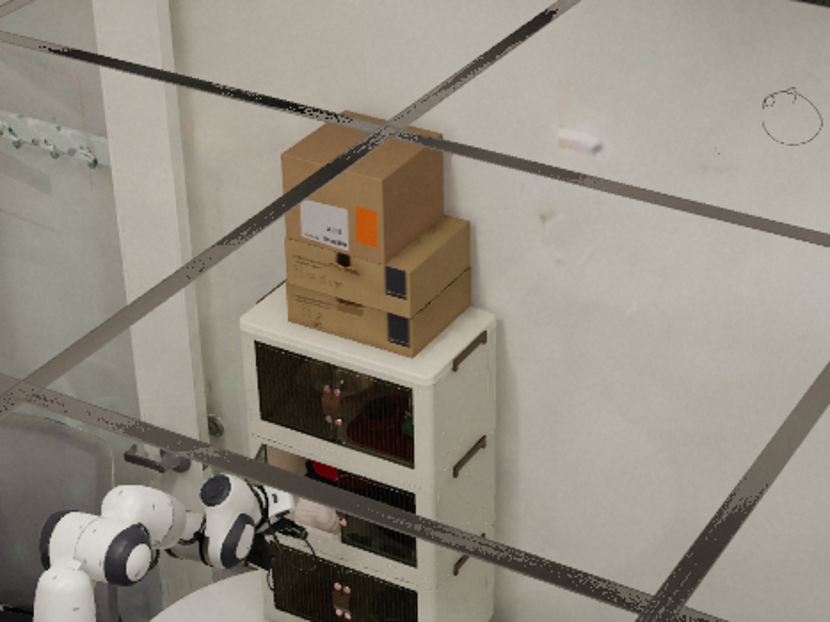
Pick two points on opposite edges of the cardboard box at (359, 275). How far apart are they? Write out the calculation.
Physical size ≈ 37.3 cm
Endpoints: (295, 284), (470, 260)
Size in pixels = √((470 - 295)² + (284 - 260)²) = 177 px
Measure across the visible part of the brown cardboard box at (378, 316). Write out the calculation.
Physical size ≈ 35.4 cm
Endpoints: (298, 323), (465, 310)
Size in pixels = √((465 - 298)² + (323 - 310)²) = 168 px
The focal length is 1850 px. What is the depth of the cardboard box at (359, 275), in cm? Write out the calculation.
Distance from the camera = focal length × physical size / size in pixels = 1850 × 37.3 / 177 = 389.9 cm
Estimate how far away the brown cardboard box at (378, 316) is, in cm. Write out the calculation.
Distance from the camera = focal length × physical size / size in pixels = 1850 × 35.4 / 168 = 389.8 cm
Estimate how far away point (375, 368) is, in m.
3.786
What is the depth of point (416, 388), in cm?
376.1
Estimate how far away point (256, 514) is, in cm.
373.9
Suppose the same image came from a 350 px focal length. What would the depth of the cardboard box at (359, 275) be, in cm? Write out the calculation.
Distance from the camera = focal length × physical size / size in pixels = 350 × 37.3 / 177 = 73.8 cm
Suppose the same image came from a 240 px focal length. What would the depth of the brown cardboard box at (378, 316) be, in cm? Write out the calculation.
Distance from the camera = focal length × physical size / size in pixels = 240 × 35.4 / 168 = 50.6 cm
